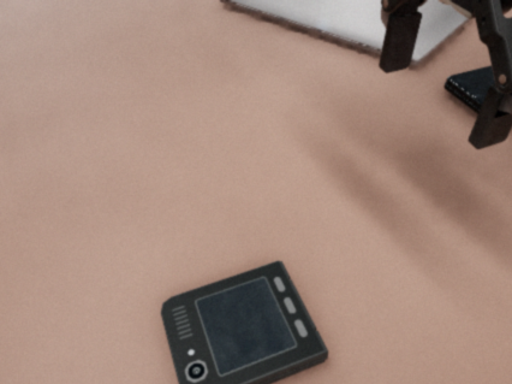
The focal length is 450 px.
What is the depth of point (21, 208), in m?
0.365
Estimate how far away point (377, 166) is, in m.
0.390
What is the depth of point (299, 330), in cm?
26.6
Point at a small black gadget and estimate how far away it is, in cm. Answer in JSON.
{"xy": [215, 330], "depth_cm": 26.8}
